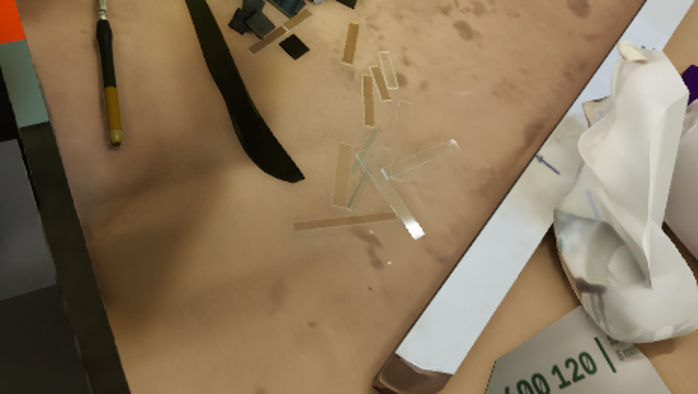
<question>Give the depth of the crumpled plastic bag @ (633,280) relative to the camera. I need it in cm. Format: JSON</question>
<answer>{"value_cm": 61.2}</answer>
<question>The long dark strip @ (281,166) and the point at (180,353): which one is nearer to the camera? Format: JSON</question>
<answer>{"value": "point at (180,353)"}</answer>
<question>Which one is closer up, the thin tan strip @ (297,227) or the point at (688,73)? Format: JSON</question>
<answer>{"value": "thin tan strip @ (297,227)"}</answer>
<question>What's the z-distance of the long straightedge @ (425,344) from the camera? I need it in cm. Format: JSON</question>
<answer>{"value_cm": 56.4}</answer>
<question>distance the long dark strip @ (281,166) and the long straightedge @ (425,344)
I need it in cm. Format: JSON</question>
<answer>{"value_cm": 20.6}</answer>
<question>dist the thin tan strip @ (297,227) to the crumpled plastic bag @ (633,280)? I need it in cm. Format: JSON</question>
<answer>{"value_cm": 30.1}</answer>
